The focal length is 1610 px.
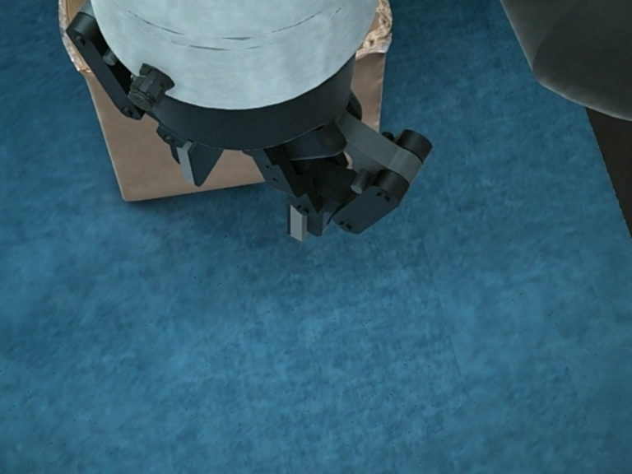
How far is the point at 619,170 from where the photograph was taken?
1.06 m

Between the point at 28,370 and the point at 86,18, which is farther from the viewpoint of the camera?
the point at 28,370

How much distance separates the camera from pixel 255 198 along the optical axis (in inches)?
34.50

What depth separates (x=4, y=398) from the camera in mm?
835

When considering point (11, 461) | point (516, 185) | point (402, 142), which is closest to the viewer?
point (402, 142)

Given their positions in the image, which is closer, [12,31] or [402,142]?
[402,142]

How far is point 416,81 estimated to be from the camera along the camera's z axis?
0.90 m

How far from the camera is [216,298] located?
2.809 ft

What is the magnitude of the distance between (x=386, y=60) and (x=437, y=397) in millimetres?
196

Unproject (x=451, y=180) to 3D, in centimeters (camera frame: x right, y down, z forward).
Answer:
(7.4, -3.1, 88.2)

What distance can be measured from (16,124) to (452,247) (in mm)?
248

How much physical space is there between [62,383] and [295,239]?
0.14 metres

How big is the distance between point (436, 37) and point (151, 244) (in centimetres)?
20.1

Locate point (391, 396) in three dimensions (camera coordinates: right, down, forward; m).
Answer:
(0.039, 0.083, 0.840)

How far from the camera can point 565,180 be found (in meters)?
0.88

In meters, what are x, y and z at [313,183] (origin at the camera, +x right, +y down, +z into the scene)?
(-0.001, -0.020, 0.599)

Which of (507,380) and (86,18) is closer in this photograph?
(86,18)

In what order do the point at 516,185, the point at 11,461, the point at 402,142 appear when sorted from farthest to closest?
the point at 516,185, the point at 11,461, the point at 402,142

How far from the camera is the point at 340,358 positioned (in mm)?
846

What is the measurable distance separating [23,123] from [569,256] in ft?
1.01

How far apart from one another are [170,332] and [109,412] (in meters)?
0.05

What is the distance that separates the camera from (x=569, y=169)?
88.6 centimetres

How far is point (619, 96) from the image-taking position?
37.2 centimetres
